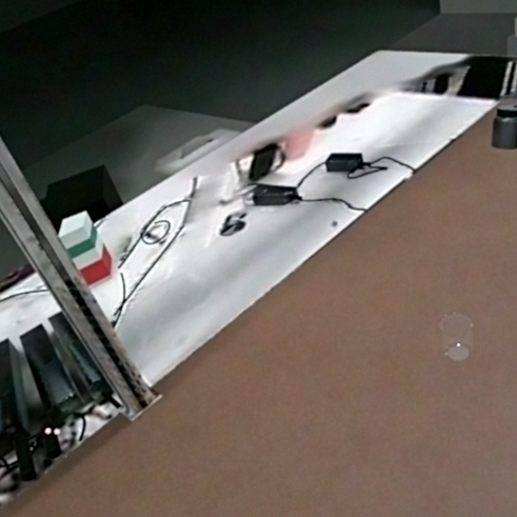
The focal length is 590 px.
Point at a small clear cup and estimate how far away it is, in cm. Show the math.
Position in the image: (460, 338)
Opposite edges: (455, 312), (455, 363)
Apparent size = 363 − 312 = 51 px
Real size ≈ 7.5 cm
Depth = focal length × real size / apparent size = 590 × 7.5 / 51 = 86.8 cm
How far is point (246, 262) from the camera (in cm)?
123.5
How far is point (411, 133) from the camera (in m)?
1.52
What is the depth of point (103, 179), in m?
2.04
